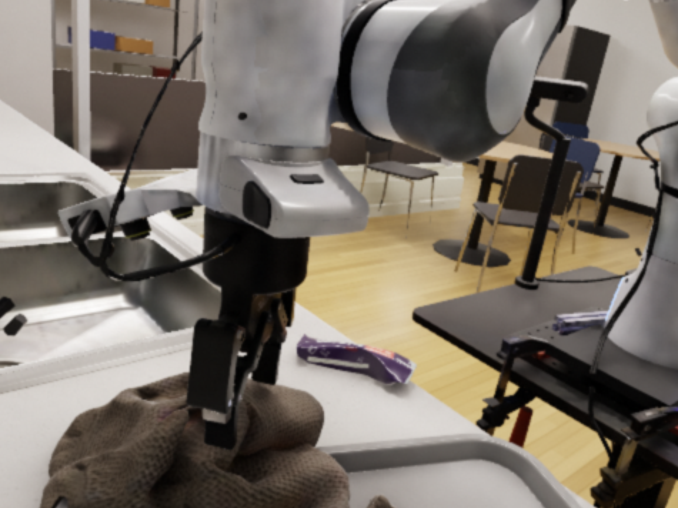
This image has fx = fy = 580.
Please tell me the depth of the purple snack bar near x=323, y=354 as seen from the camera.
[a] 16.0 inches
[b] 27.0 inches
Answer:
[b]
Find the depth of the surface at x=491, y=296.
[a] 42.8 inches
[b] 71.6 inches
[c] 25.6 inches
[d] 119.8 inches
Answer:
[a]
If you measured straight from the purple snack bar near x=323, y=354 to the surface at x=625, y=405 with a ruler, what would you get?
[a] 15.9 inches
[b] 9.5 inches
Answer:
[a]
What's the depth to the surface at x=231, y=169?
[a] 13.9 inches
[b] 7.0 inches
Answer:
[a]
